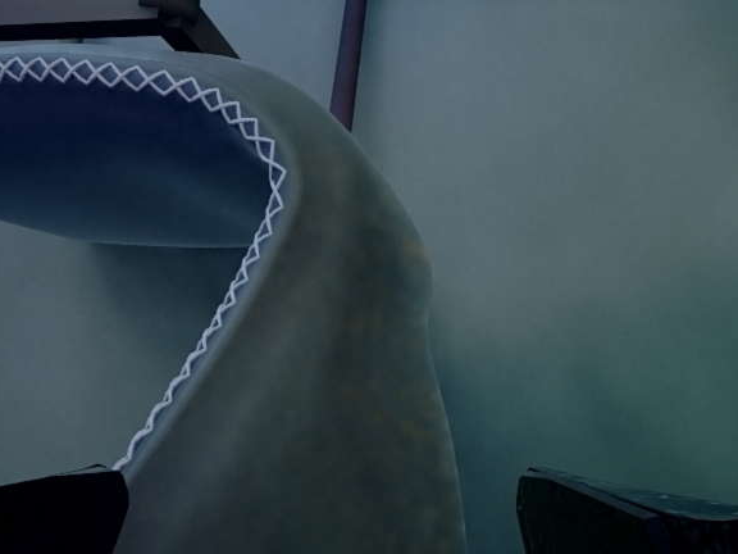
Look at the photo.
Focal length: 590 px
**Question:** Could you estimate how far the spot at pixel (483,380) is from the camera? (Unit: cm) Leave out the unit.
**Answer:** 62.1

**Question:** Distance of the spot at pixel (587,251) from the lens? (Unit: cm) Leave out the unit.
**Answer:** 61.6

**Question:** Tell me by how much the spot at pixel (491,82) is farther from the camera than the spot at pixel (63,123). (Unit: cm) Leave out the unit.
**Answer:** 35.9

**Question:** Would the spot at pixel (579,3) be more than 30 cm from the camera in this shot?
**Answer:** Yep

